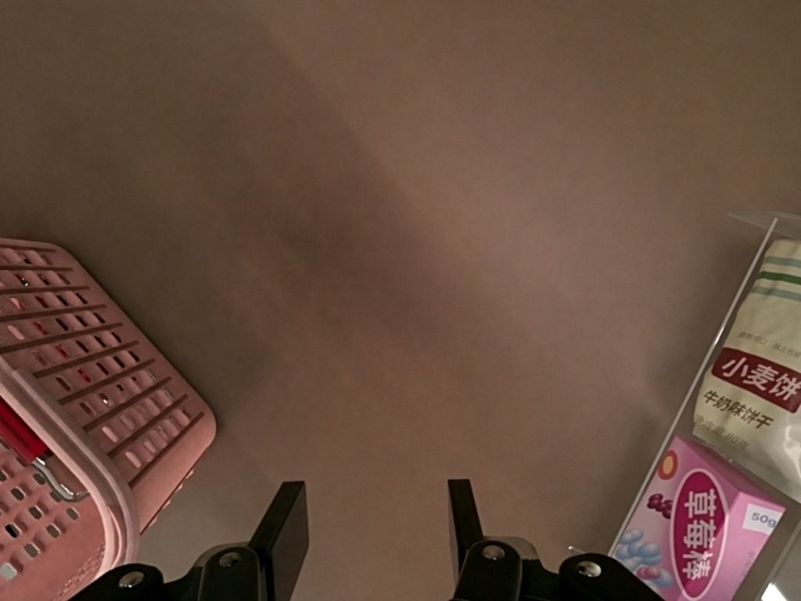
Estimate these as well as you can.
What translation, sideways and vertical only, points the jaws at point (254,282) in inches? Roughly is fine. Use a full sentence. Lining up the fingers on point (254,282) means moving them 5 in to the left and 2 in up.
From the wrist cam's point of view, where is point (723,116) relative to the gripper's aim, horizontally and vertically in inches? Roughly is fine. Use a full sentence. For a straight-on approach to point (723,116), shift the end effector 10 in to the right and 7 in up.
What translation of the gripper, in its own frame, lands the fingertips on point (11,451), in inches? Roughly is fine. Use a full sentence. In the tool frame, the offset from the fingertips to point (11,451) is 13 in to the left, 4 in down and 11 in forward.
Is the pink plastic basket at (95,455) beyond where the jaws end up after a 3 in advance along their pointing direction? Yes.
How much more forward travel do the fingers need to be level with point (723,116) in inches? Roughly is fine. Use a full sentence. In the pointing direction, the distance still to close between the jaws and point (723,116) is 10 in.
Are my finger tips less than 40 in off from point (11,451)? Yes.
